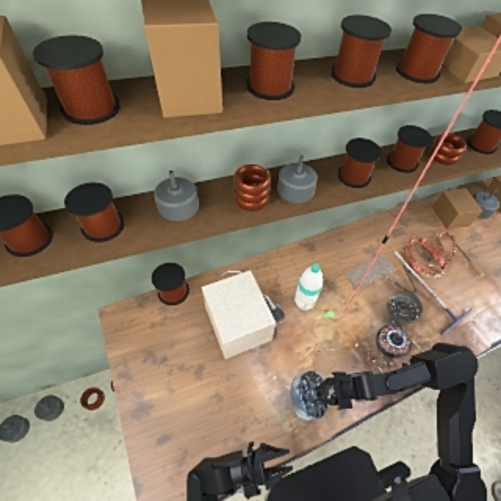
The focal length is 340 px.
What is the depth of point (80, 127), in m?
0.756
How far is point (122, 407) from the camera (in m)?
1.177
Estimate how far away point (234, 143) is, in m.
1.166
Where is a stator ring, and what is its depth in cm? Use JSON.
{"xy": [404, 351], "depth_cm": 130.6}
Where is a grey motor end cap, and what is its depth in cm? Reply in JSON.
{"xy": [398, 307], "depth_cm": 146.5}
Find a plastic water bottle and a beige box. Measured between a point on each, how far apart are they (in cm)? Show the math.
Plastic water bottle: pixel (309, 282), depth: about 127.0 cm
Beige box: pixel (240, 310), depth: about 123.4 cm
Offset in the image plane: about 27.2 cm
Depth offset = 127.0 - 123.4 = 3.6 cm
Distance = sqrt(offset in the image plane^2 + depth offset^2) = sqrt(27.2^2 + 3.6^2) = 27.4 cm
